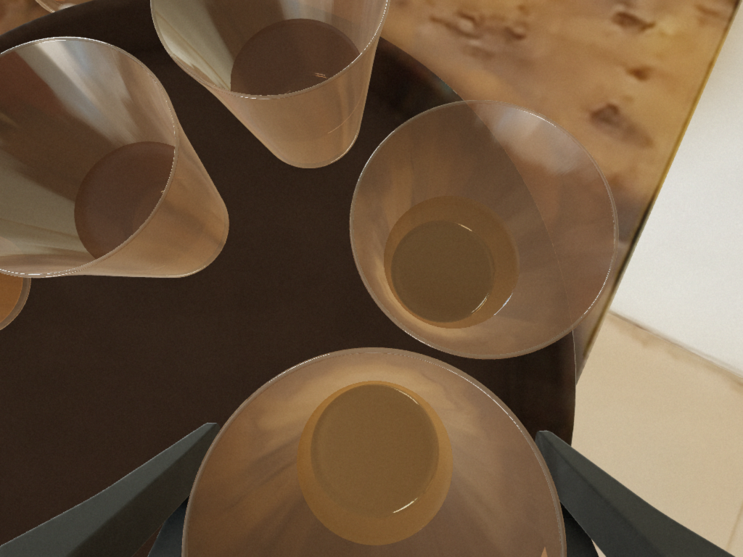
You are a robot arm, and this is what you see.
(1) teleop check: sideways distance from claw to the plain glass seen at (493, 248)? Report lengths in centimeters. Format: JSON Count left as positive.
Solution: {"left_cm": -4.7}
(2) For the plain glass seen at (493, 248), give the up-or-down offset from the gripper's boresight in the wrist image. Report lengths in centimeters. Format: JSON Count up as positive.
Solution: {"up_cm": 1.9}
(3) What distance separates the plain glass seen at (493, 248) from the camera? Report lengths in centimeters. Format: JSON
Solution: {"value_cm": 18.0}
